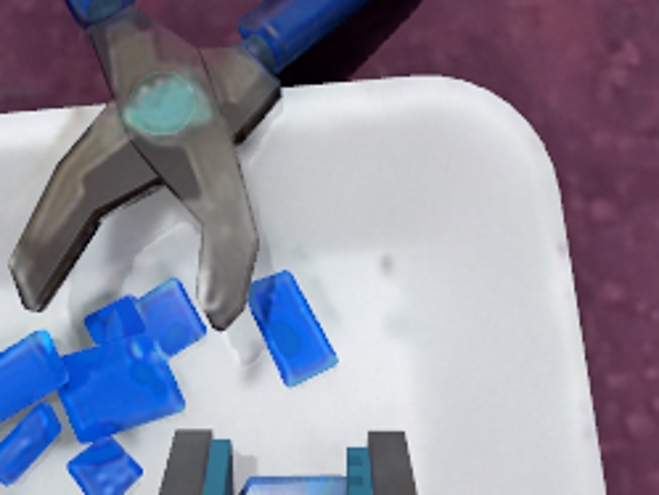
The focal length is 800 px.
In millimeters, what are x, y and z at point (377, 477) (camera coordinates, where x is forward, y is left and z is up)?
(118, -7, -33)

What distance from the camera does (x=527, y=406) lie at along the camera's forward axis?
0.138 m

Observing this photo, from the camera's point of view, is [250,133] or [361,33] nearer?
[250,133]

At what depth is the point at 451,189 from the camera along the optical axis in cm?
14.5

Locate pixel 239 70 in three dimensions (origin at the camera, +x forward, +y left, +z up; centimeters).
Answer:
(13.2, 1.5, 3.0)

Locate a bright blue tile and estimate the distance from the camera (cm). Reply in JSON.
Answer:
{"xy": [1, 385], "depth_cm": 14.5}

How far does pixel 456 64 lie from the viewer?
0.535ft

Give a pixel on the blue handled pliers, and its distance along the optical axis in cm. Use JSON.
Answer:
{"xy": [141, 152], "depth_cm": 12.9}

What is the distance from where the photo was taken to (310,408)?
0.497 feet

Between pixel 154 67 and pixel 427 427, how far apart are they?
0.080 m

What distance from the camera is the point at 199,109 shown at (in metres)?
0.130

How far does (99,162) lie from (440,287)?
0.212ft

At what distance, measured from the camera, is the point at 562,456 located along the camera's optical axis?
13.4cm

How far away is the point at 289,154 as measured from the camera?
142mm

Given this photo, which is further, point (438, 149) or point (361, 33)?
point (361, 33)

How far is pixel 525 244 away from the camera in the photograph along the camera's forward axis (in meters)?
0.139

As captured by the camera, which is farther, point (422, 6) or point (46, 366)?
point (422, 6)

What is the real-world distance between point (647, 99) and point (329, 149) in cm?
7.0

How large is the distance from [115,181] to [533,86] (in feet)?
0.287
